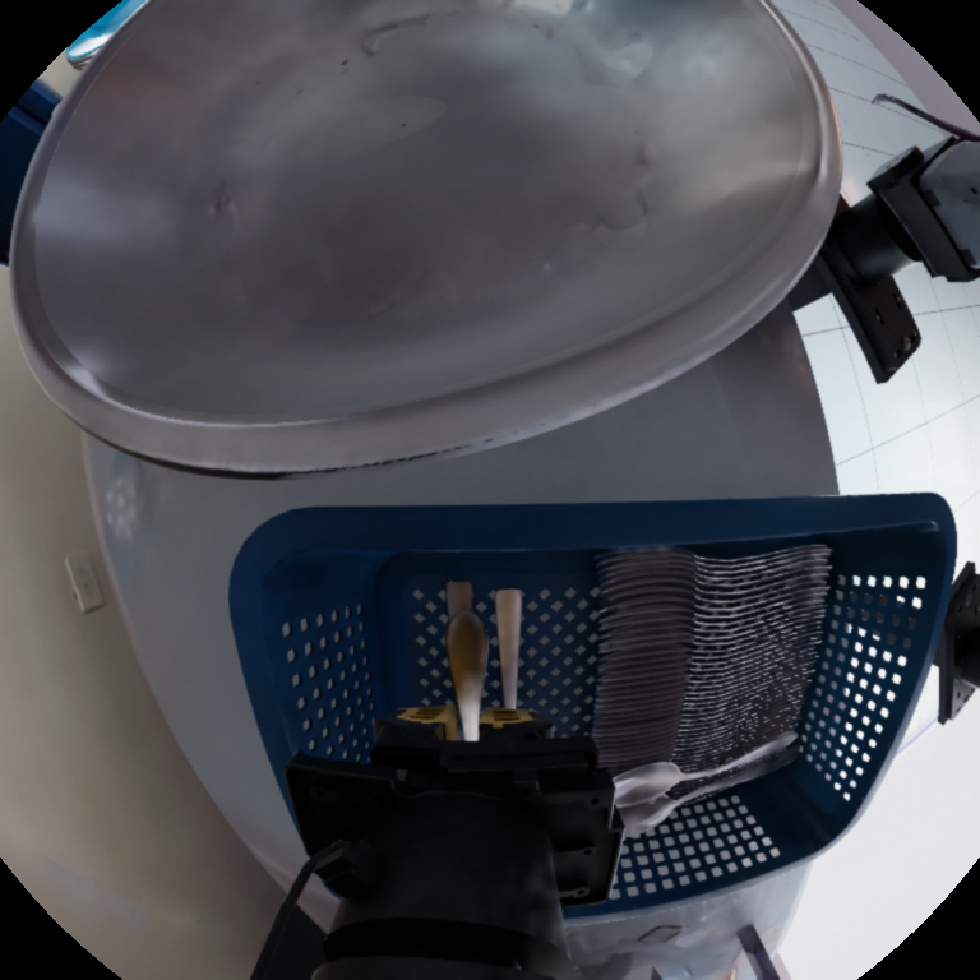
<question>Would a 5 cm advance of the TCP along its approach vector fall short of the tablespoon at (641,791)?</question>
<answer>no</answer>
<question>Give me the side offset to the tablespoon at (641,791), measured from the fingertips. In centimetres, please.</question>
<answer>Should be 11.2 cm right.</answer>
